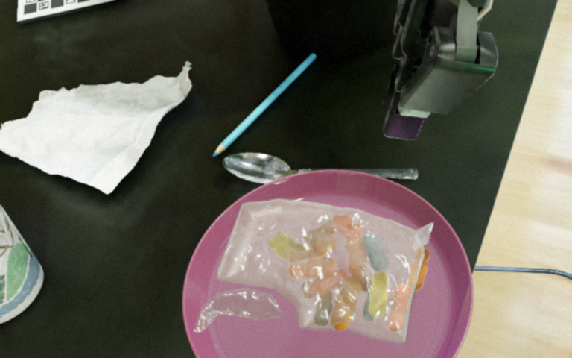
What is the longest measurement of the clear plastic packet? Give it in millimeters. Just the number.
133
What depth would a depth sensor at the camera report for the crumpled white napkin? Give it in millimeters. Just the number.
475
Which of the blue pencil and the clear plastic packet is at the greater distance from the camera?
blue pencil
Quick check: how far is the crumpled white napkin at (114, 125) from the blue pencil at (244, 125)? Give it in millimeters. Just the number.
134
